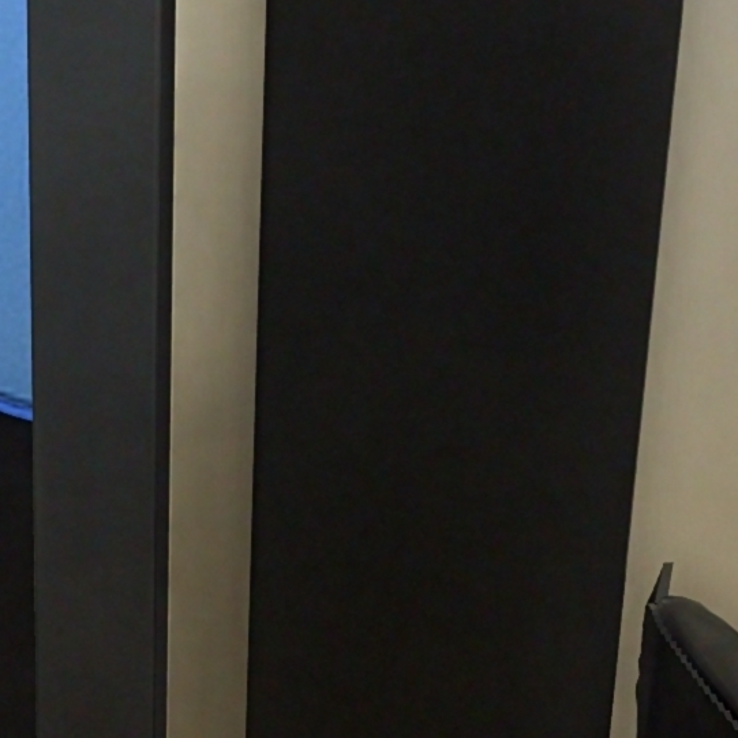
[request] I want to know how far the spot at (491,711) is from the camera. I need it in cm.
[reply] 9.4
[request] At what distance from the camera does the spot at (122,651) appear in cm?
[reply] 14.3
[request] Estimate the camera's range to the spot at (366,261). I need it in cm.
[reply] 8.7
